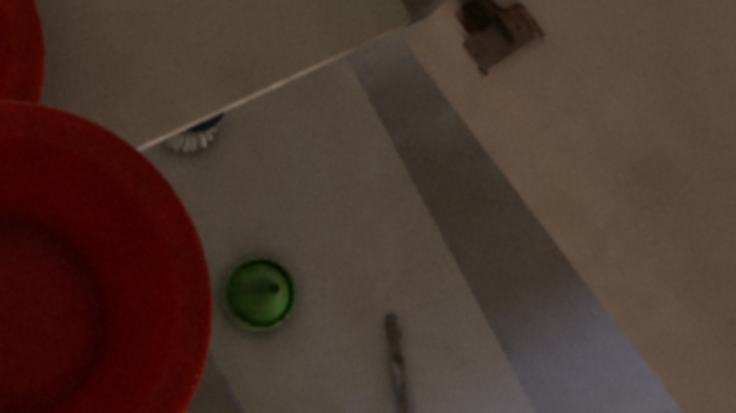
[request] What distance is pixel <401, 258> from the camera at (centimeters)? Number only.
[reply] 142.9
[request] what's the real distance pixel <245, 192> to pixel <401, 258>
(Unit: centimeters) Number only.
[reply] 16.7
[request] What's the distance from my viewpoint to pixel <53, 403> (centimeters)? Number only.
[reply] 54.7
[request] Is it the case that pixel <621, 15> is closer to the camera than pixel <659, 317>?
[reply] yep
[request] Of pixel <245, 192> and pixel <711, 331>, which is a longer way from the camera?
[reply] pixel <245, 192>
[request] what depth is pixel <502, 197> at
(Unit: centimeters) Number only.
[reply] 173.3
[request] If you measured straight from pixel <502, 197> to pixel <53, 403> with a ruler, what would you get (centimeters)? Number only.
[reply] 122.1
